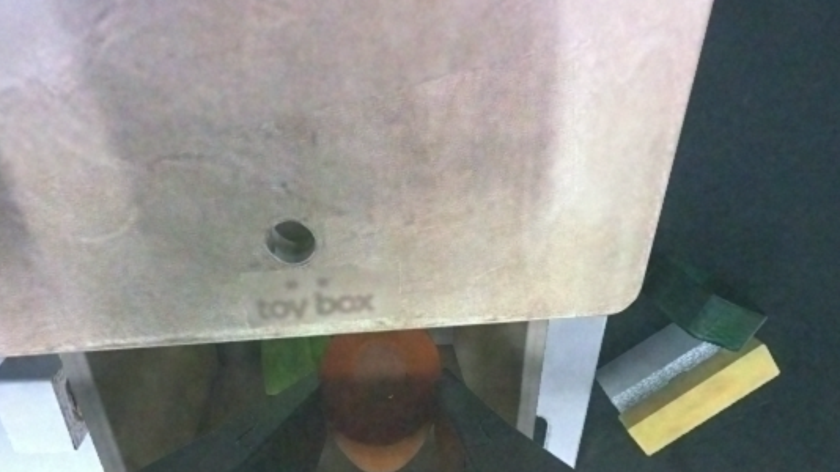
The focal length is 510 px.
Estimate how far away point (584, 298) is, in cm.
11.3
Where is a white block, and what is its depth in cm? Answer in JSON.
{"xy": [661, 351], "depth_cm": 25.7}
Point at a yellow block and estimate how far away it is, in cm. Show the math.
Position in the image: (650, 425)
Opposite edges: (632, 436), (767, 350)
Span in the image = √((767 - 632)² + (436 - 350)²) = 160 px
True span ≈ 7.5 cm
Distance from the camera = focal length × true span / span in the image = 510 × 7.5 / 160 = 23.9 cm
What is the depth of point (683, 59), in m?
0.093
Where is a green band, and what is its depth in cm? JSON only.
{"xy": [700, 293], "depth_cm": 21.7}
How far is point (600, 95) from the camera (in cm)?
9.3
